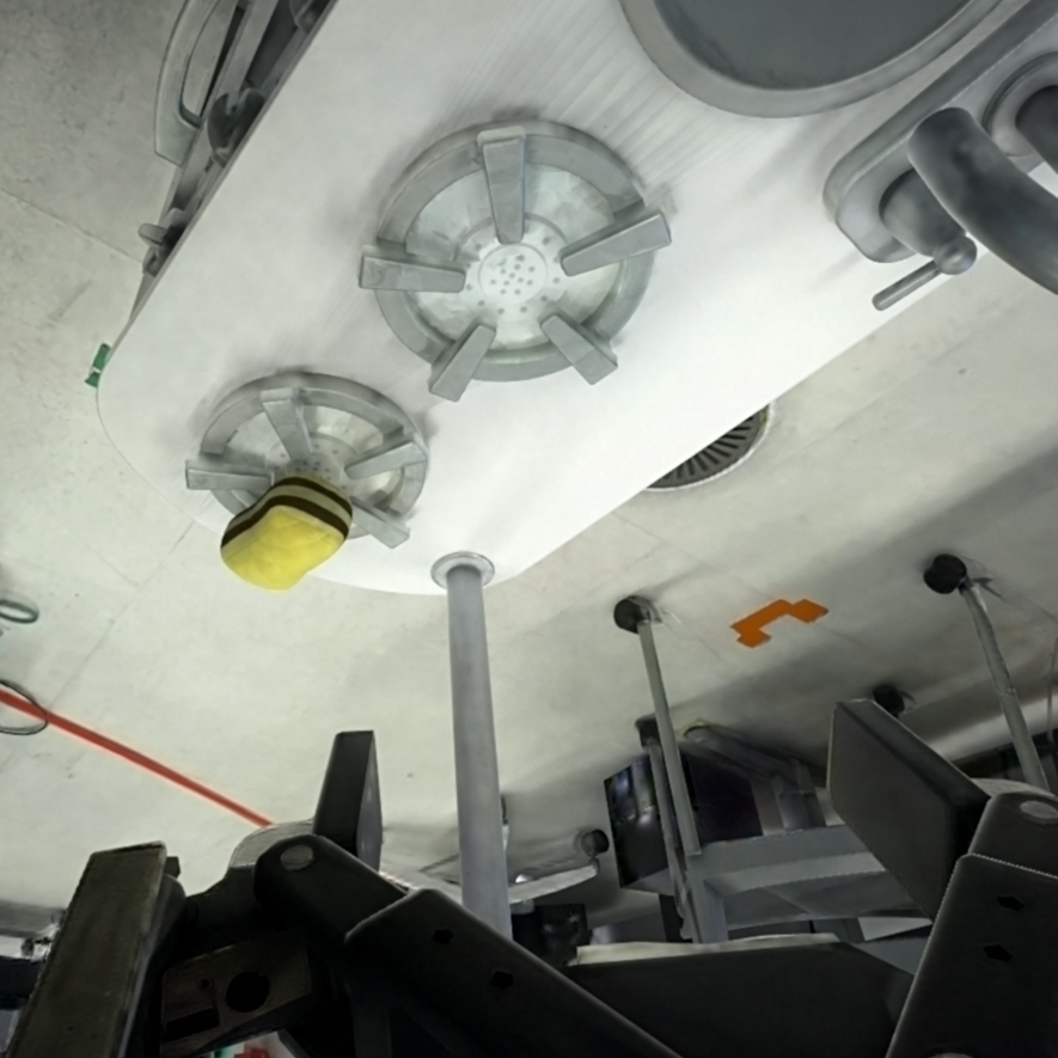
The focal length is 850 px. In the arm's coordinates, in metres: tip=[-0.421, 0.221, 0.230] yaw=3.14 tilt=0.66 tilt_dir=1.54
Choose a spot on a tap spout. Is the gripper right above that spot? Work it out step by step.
Tap spout: at (1001, 215)
Where the gripper would land: (496, 98)
Error right in the image ~ 0.134 m
Error up in the image ~ 0.022 m (measured parallel to the ground, though from here the point appears below the landing spot)
Image right, in the arm's axes = (cos(yaw), sin(yaw)) = (cos(3.14), sin(3.14)) = (-1.000, 0.002)
Image up, in the arm's axes = (-sin(yaw), cos(yaw)) = (-0.002, -1.000)
Move = error right * image right + error up * image up = 0.134 * (-1.000, 0.002) + 0.022 * (-0.002, -1.000) = (-0.134, -0.022) m
Target = tip + move = (-0.421, 0.221) + (-0.134, -0.022) = (-0.555, 0.199) m
Distance to move = sqrt((-0.134)**2 + (-0.022)**2) = 0.136 m
Lined up (within 0.02 m)? 0.136 >= 0.02, so no
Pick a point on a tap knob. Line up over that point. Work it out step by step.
Tap knob: at (947, 240)
Where the gripper would land: (496, 98)
Error right in the image ~ 0.175 m
Error up in the image ~ -0.038 m
Image right, in the arm's axes = (cos(yaw), sin(yaw)) = (cos(3.14), sin(3.14)) = (-1.000, 0.002)
Image up, in the arm's axes = (-sin(yaw), cos(yaw)) = (-0.002, -1.000)
Move = error right * image right + error up * image up = 0.175 * (-1.000, 0.002) + (-0.038) * (-0.002, -1.000) = (-0.175, 0.038) m
Target = tip + move = (-0.421, 0.221) + (-0.175, 0.038) = (-0.596, 0.259) m
Distance to move = sqrt((-0.175)**2 + 0.038**2) = 0.179 m
Lined up already (within 0.02 m)? 0.179 >= 0.02, so no
